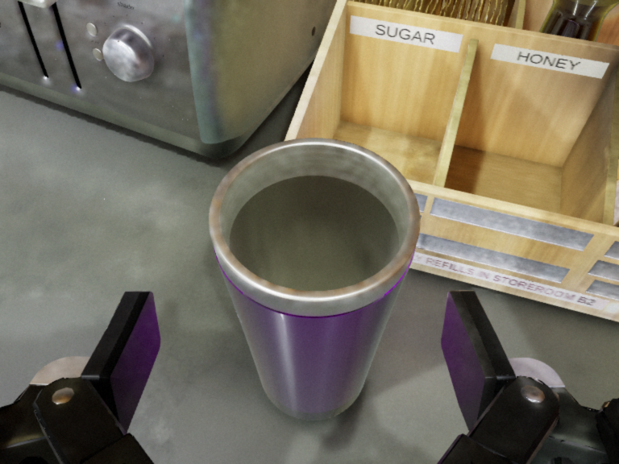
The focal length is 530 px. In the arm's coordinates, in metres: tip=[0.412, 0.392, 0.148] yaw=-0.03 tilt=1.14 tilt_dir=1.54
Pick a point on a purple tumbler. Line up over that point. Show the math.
Purple tumbler: at (305, 312)
Where the gripper would land: (305, 441)
Gap right in the picture ≈ 0.001 m
Gap up in the picture ≈ 0.004 m
Picture right, in the arm's axes = (cos(yaw), sin(yaw)) = (cos(-0.03), sin(-0.03)) = (1.000, -0.030)
Picture up, in the arm's axes = (-sin(yaw), cos(yaw)) = (0.030, 1.000)
Move = gap right × picture right + gap up × picture up = 0.001 × (1.000, -0.030) + 0.004 × (0.030, 1.000) = (0.001, 0.004) m
New position = tip + move = (0.412, 0.392) + (0.001, 0.004) = (0.413, 0.396) m
Distance to move = √(0.001² + 0.004²) = 0.004 m
Lined up to begin with (within 0.02 m)? 0.004 < 0.02, so yes
